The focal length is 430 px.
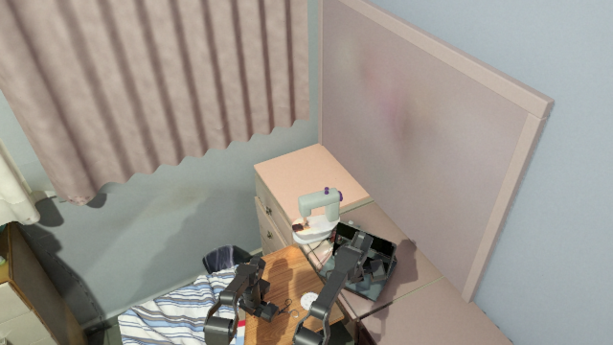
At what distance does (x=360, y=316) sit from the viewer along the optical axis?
1584mm

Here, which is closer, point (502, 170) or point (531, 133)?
point (531, 133)

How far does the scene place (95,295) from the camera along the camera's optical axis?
2.280 metres

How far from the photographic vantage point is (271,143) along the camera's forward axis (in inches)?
90.37

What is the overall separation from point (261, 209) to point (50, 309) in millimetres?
1046

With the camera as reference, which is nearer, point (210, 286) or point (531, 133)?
point (531, 133)

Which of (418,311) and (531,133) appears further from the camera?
(418,311)

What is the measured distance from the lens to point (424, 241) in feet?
5.771

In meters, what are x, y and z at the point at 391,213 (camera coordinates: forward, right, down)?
(1.935, 0.379, 0.182)

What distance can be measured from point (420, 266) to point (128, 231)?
1.404 metres

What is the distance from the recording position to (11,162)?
5.477 feet

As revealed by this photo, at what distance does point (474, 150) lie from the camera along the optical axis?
1.338 m

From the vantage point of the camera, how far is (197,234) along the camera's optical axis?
2402 mm

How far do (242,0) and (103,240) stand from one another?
130.7 cm

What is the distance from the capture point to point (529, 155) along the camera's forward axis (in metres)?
1.164

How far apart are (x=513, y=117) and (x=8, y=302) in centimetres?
182.7

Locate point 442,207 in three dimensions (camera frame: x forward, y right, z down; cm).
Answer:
(157.7, 49.7, 12.7)
